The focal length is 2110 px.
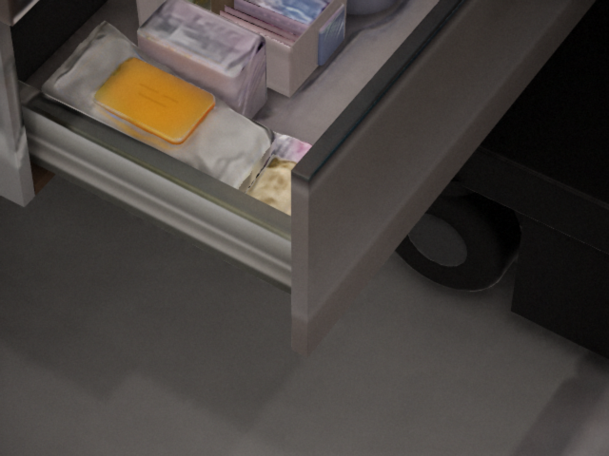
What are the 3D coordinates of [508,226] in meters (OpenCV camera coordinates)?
(0.233, -0.002, 2.410)

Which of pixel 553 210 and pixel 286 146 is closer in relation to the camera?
pixel 286 146

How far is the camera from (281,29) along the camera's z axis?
6.792ft

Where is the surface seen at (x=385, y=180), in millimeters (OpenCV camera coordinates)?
(73, -43, 1897)

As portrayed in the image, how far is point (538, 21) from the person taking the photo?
208.2 cm

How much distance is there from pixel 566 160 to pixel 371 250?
40.6cm

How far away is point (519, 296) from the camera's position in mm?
2431

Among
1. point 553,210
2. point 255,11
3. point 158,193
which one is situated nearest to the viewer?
point 158,193

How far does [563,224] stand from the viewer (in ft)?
7.514

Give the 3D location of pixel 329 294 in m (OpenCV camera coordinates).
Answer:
(0.023, 0.060, 1.901)

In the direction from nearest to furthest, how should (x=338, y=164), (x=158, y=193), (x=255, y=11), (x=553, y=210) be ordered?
(x=338, y=164)
(x=158, y=193)
(x=255, y=11)
(x=553, y=210)

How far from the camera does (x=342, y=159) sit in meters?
1.779

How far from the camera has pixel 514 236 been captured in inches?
95.35

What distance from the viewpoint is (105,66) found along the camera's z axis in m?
2.012

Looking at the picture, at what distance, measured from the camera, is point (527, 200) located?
90.45 inches

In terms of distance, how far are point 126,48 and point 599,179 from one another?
21.74 inches

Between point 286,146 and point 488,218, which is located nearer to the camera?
point 286,146

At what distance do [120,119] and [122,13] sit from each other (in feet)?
0.707

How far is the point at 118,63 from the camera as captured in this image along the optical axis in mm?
2017

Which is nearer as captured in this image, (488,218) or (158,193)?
(158,193)

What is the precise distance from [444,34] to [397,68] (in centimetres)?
7.5

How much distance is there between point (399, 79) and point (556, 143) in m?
0.513

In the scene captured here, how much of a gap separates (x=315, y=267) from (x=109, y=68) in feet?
1.050
